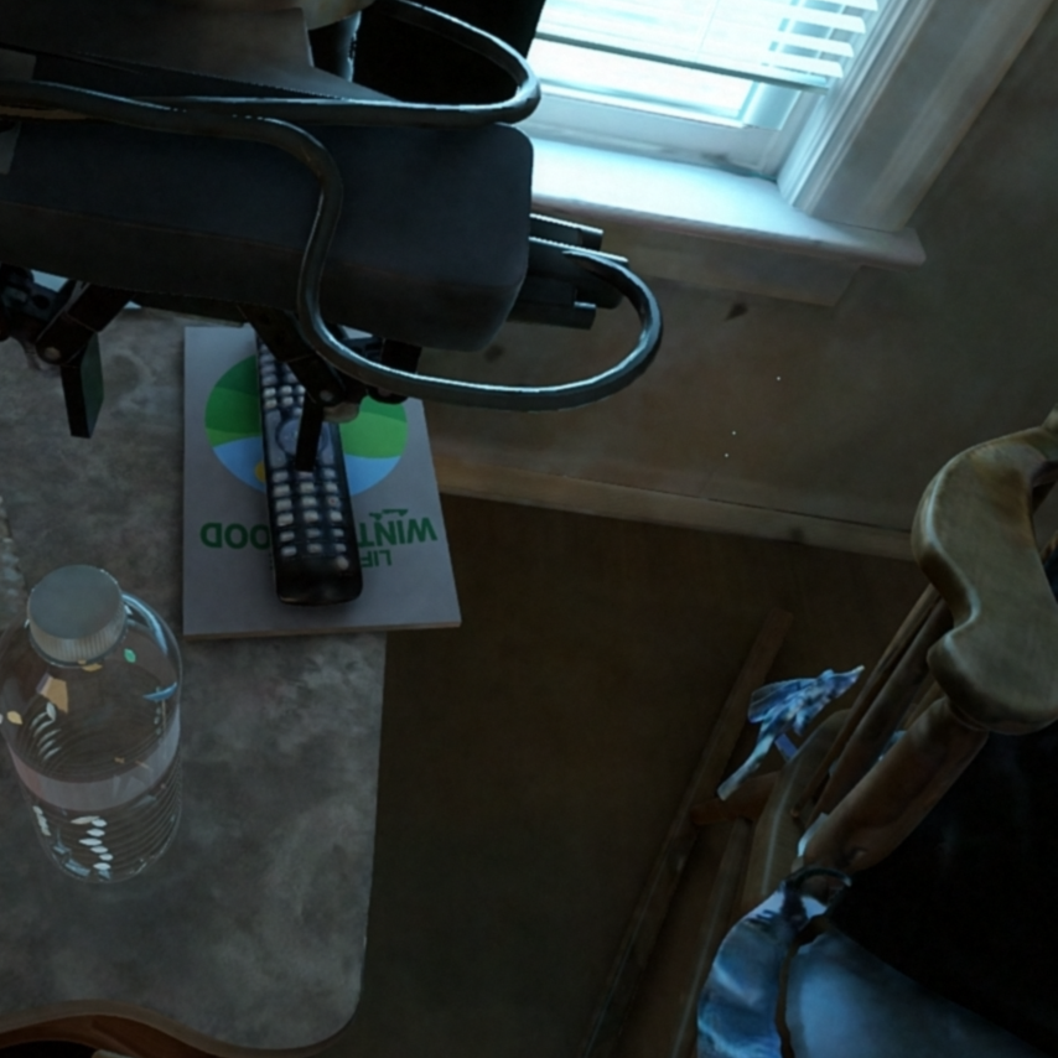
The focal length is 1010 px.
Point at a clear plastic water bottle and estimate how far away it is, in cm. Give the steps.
Position in the image: (100, 803)
Edges: (11, 754), (179, 726)
Apparent size = sqrt((179 - 11)**2 + (754 - 726)**2) = 170 px
True size ~ 5.8 cm
Depth = focal length * true size / apparent size = 1010 * 5.8 / 170 = 34.5 cm
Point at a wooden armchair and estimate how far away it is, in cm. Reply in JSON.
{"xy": [990, 633], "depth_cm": 47.0}
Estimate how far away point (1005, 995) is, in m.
0.546
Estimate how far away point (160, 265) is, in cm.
18.3
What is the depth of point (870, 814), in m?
0.548
